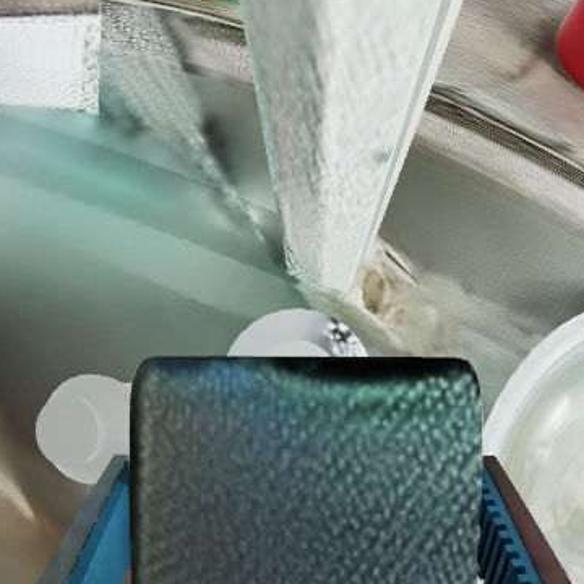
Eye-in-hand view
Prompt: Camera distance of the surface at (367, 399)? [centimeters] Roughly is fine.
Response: 11

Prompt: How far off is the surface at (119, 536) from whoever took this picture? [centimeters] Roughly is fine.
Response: 10

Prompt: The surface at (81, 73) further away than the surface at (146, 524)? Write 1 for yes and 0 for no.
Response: 1

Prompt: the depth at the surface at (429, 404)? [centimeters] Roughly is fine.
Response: 10

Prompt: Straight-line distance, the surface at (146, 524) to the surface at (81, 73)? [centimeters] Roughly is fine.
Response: 14

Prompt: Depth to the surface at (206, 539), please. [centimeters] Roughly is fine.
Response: 10

